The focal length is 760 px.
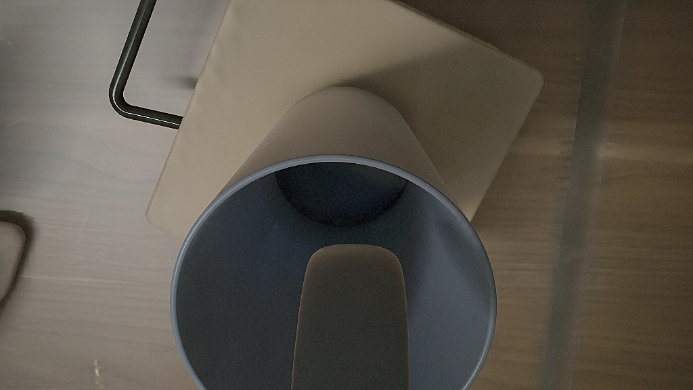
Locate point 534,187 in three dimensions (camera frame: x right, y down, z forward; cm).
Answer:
(12.1, -0.5, 48.9)

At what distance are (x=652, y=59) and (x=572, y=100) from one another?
53mm

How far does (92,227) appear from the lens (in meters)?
0.501

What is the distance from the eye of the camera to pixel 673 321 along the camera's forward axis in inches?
20.31

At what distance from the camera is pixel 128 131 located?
481mm

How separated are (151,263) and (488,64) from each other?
270mm

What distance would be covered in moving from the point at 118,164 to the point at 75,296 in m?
0.099

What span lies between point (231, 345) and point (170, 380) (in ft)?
1.042

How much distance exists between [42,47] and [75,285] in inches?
6.22

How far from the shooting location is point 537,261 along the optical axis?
0.504 m

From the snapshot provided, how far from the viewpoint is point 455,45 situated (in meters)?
0.354

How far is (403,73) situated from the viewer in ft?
1.174

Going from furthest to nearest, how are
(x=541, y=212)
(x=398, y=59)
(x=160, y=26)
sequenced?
1. (x=541, y=212)
2. (x=160, y=26)
3. (x=398, y=59)

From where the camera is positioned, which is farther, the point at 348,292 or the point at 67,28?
the point at 67,28

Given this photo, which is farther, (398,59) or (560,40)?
(560,40)

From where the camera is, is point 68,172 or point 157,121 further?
point 68,172

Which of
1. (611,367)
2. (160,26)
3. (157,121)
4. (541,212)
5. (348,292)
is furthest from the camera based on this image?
(611,367)

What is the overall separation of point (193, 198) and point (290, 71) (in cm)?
8.0

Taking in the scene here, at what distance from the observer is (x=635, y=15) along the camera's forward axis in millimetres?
458

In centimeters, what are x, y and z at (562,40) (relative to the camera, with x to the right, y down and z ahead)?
(13.1, -9.4, 46.2)

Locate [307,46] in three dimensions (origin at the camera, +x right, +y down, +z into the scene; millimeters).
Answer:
(-18, -69, 355)

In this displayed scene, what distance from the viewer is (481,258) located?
200mm

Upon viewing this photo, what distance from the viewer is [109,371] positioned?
532mm
